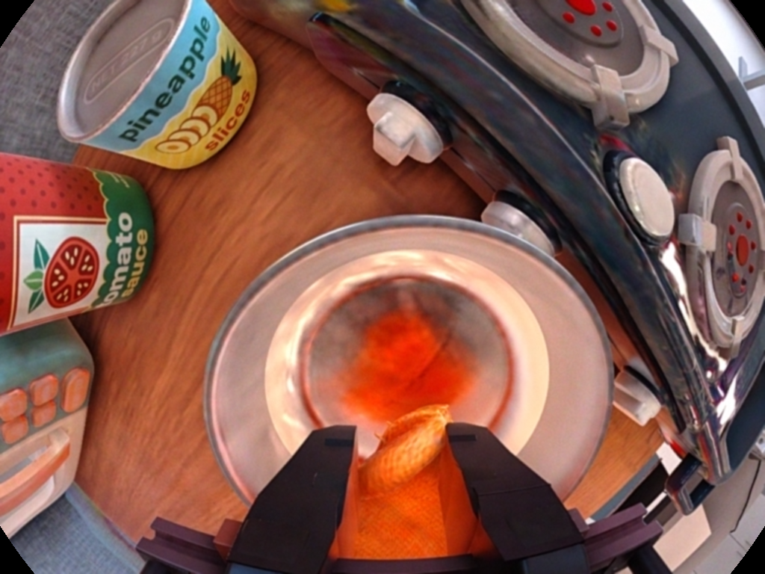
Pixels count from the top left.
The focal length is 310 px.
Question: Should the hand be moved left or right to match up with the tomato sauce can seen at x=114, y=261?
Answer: Left, no doubt.

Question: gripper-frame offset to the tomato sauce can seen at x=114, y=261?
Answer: Go 11.1 cm to the left, 5.0 cm up and 2.4 cm forward.

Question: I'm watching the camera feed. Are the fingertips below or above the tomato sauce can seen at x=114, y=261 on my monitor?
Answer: The fingertips appear below the tomato sauce can seen at x=114, y=261 in the photo.

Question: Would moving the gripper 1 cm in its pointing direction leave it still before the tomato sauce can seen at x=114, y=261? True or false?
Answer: True.

